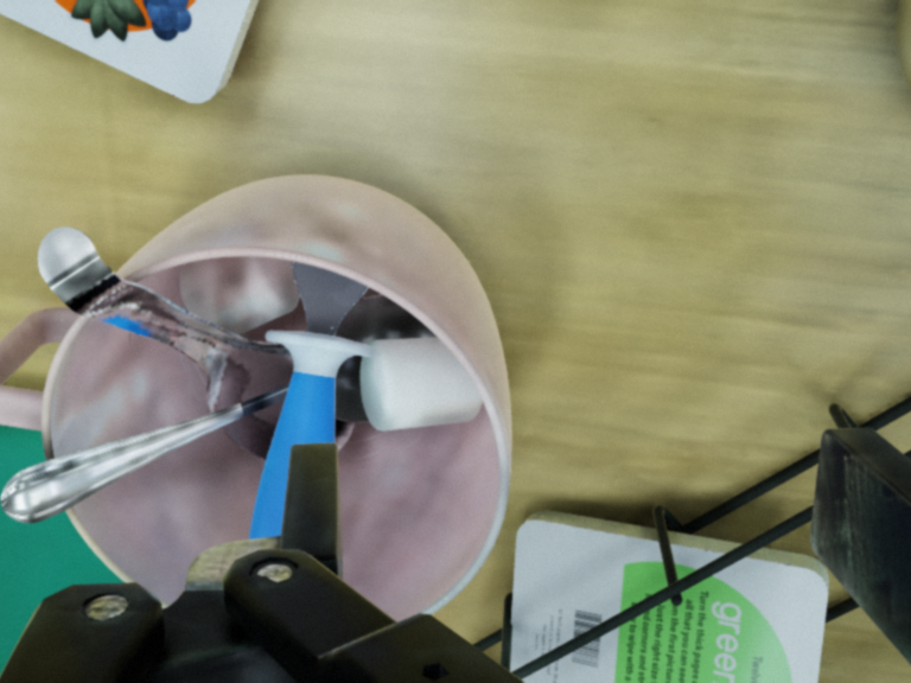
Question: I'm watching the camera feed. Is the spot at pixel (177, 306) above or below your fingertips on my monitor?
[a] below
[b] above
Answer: [b]

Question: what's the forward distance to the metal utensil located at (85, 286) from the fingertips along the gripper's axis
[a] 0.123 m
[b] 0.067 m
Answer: [b]

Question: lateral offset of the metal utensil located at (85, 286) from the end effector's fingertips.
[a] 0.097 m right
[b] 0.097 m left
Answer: [b]

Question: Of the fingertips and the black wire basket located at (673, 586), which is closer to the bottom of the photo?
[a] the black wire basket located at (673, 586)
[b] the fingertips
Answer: [a]

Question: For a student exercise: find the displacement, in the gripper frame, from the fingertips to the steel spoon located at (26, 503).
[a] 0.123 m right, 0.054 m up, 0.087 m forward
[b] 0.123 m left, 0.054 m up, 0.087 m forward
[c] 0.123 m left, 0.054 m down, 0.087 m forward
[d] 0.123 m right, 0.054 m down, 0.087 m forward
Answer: [c]

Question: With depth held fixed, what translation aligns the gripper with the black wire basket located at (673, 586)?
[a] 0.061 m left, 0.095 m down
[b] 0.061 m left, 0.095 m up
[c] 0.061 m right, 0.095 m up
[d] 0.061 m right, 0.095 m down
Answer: [d]

